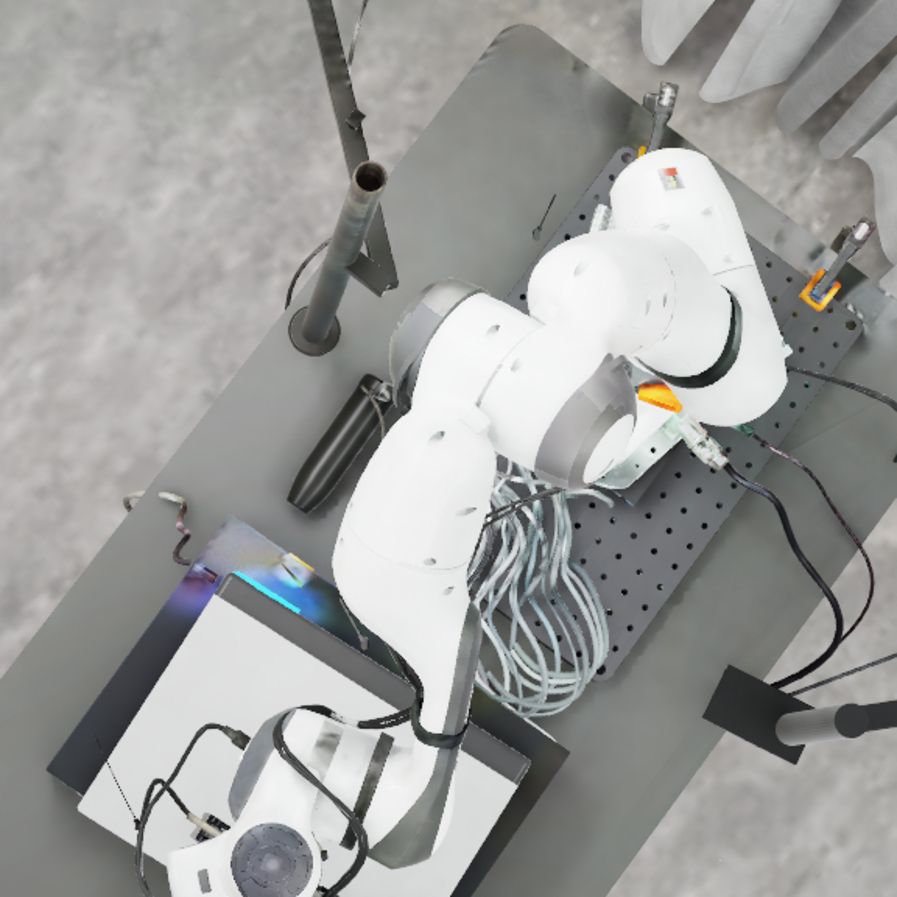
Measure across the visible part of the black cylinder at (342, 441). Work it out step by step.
Actual span ≈ 15.1 cm
Endpoints: (296, 509), (384, 381)
Apparent span = √((384 − 296)² + (509 − 381)²) = 155 px
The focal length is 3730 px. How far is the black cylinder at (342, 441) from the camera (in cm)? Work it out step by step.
Distance = focal length × actual span / apparent span = 3730 × 15.1 / 155 = 363.4 cm
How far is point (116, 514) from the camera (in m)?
4.555
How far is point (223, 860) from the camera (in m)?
3.142
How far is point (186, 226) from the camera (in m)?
4.600
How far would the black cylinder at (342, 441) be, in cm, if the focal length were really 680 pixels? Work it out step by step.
Distance = focal length × actual span / apparent span = 680 × 15.1 / 155 = 66.2 cm
